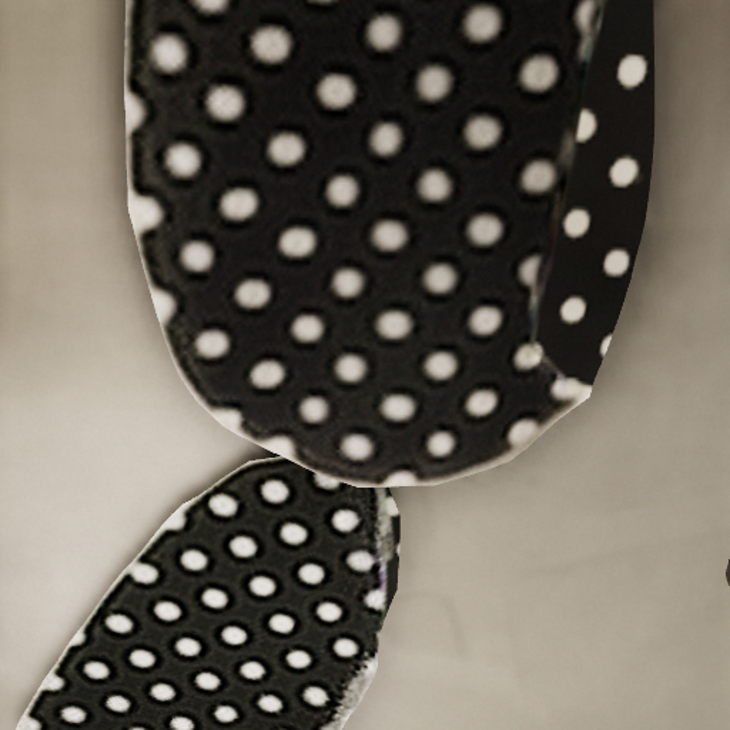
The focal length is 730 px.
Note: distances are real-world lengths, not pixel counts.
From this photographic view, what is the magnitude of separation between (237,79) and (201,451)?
5.1 cm

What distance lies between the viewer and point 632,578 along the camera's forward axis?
4.61 inches

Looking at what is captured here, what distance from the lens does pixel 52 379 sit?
0.10 m

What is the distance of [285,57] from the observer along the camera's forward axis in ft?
0.26

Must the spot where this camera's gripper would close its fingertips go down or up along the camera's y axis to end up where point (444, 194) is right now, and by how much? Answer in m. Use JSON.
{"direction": "up", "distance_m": 0.029}

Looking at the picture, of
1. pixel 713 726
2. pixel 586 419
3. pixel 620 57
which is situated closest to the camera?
pixel 620 57

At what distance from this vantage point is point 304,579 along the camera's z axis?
0.369 feet

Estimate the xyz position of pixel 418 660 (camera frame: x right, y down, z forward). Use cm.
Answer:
(0.9, 5.0, 12.3)

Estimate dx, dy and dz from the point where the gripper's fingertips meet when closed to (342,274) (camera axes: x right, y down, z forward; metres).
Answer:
(-0.001, -0.020, 0.021)

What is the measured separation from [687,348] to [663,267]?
0.01m

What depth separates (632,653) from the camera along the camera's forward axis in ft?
0.41

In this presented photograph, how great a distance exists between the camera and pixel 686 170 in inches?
3.58

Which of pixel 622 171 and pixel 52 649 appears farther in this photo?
pixel 52 649

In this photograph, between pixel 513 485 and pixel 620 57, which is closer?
pixel 620 57

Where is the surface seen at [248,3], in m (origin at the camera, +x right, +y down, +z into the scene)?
(-0.012, -0.038, 0.077)

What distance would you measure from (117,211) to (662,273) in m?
0.07

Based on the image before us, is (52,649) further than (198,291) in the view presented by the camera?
Yes

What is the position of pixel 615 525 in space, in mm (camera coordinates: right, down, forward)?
(38, 25, 113)

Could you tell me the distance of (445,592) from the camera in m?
0.12

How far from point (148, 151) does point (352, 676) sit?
8.7 cm

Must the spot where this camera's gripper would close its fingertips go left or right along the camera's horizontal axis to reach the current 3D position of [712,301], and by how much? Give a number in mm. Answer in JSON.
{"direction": "right", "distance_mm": 49}

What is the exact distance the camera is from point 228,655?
0.12 meters

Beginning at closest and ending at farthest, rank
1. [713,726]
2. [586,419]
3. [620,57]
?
[620,57] < [586,419] < [713,726]

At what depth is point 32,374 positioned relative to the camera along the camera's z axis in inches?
3.93

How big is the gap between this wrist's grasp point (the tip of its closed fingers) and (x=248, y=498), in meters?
0.04

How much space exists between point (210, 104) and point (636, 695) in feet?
0.38

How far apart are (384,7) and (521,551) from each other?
0.260 feet
